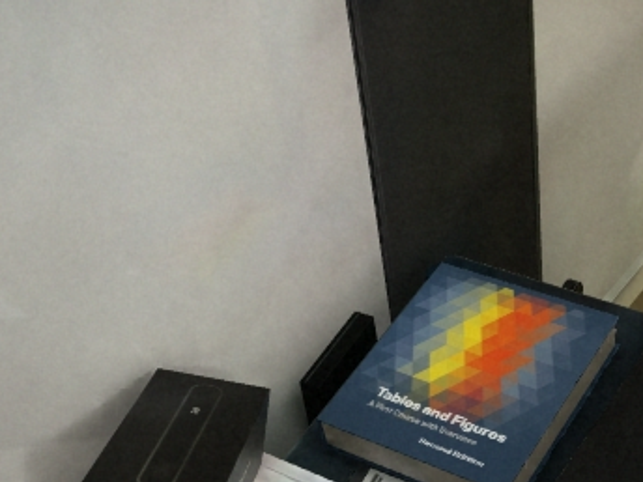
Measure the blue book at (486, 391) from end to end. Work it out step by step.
Real size ~ 20.5 cm
Edge pixels: (389, 329), (561, 438)
Size in pixels = sqrt((561 - 389)**2 + (438 - 329)**2) = 204 px
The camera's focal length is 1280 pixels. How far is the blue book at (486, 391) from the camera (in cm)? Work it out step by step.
Depth = focal length * real size / size in pixels = 1280 * 20.5 / 204 = 128.6 cm
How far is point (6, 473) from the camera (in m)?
1.01
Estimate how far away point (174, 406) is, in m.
1.05
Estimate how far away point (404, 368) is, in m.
1.24
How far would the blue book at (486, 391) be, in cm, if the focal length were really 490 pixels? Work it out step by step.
Depth = focal length * real size / size in pixels = 490 * 20.5 / 204 = 49.2 cm
